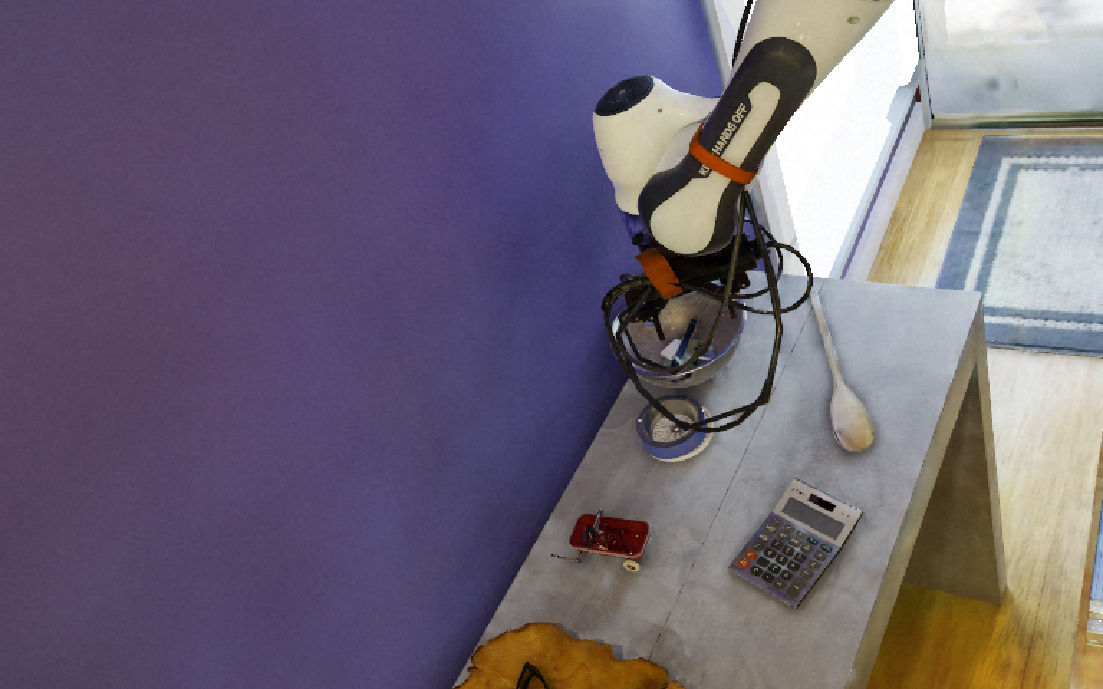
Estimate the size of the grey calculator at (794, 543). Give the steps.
True span ≈ 14.3 cm
Endpoints: (762, 588), (831, 495)
Span in the image = sqrt((831 - 762)^2 + (588 - 495)^2) = 116 px
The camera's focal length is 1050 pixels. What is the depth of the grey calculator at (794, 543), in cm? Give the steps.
Depth = focal length * true span / span in the image = 1050 * 14.3 / 116 = 129.4 cm
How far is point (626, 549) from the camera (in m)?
1.301
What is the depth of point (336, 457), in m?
1.095
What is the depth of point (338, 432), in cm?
109.3
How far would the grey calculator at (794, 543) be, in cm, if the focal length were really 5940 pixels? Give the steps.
Depth = focal length * true span / span in the image = 5940 * 14.3 / 116 = 732.3 cm
